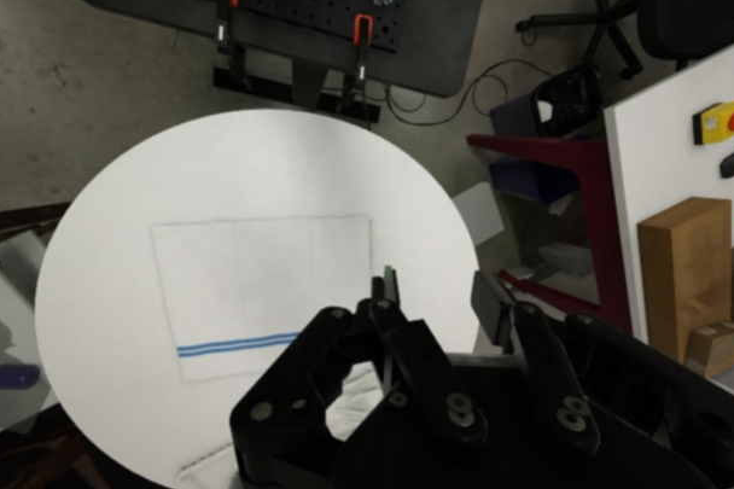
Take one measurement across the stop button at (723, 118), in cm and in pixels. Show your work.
Actual span ≈ 9.0 cm
Edge pixels: (717, 102), (731, 136)
Span in pixels = sqrt((731 - 717)^2 + (136 - 102)^2) = 37 px
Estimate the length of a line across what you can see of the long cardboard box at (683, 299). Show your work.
Actual span ≈ 43.4 cm
Edge pixels: (683, 200), (683, 358)
Span in pixels = 358 - 200 = 158 px
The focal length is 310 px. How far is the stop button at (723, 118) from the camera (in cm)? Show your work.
Distance from the camera = focal length * actual span / span in pixels = 310 * 9.0 / 37 = 75.4 cm
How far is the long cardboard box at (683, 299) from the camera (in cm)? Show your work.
Distance from the camera = focal length * actual span / span in pixels = 310 * 43.4 / 158 = 85.2 cm
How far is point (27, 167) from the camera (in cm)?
105.5
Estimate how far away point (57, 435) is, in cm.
76.4
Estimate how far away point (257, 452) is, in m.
0.075
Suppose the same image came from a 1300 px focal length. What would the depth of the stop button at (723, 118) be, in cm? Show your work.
Distance from the camera = focal length * actual span / span in pixels = 1300 * 9.0 / 37 = 316.2 cm
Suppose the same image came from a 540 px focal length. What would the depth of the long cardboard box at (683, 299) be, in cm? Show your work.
Distance from the camera = focal length * actual span / span in pixels = 540 * 43.4 / 158 = 148.3 cm
